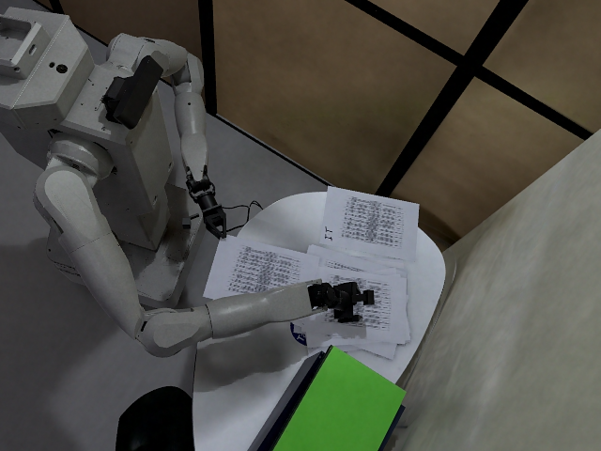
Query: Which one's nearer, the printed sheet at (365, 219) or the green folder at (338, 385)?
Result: The green folder.
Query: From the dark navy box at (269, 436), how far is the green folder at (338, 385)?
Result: 0.2 metres.
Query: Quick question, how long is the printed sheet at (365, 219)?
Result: 0.3 metres.
